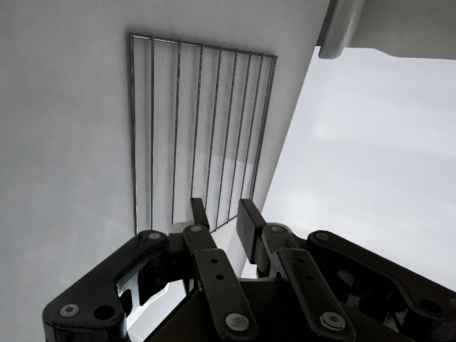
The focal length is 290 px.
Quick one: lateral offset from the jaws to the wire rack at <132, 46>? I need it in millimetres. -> left by 51 millimeters
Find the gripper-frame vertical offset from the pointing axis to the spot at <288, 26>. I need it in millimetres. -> up by 125 millimeters
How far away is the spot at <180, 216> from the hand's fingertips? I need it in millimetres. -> 119 millimeters
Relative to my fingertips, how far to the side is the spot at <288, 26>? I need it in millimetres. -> right by 116 millimeters
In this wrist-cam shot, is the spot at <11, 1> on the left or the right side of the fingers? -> left
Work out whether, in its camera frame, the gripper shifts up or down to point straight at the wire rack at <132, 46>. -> up
